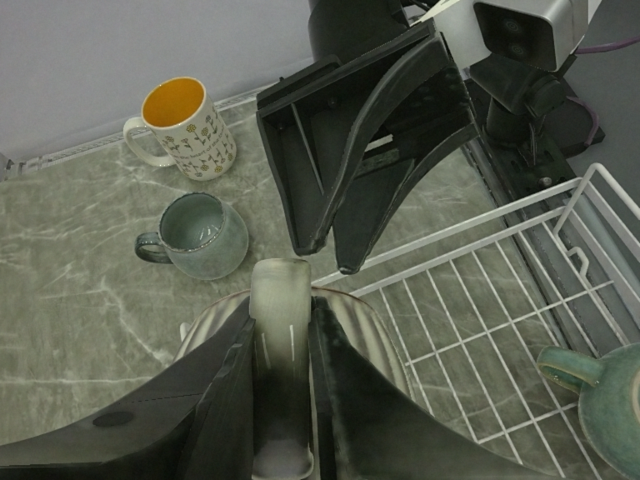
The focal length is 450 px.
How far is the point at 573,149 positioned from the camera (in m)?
0.558

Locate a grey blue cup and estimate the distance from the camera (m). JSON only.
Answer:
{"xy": [208, 236], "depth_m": 0.598}

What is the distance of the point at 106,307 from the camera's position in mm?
586

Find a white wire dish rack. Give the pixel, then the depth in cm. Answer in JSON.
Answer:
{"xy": [479, 219], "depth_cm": 42.5}

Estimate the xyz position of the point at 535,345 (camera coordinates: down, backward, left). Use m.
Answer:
(0.109, -0.465, -0.223)

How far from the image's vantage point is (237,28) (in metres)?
0.696

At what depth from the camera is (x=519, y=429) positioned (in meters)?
0.433

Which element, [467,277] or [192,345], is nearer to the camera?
[192,345]

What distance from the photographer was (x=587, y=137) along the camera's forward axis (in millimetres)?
549

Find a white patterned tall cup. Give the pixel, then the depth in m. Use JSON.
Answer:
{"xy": [194, 140], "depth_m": 0.575}

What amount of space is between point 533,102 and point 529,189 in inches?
4.36

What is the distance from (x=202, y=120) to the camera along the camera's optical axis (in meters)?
0.564

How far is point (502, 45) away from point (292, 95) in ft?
0.357

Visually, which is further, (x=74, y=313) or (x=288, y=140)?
(x=74, y=313)

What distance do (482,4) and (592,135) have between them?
0.427 metres

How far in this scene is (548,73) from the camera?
1.439 ft

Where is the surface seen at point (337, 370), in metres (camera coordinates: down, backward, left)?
(0.025, -0.087, -0.003)

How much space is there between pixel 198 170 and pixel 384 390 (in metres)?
0.586

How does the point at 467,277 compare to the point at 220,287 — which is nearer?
the point at 467,277

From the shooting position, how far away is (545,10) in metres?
0.189
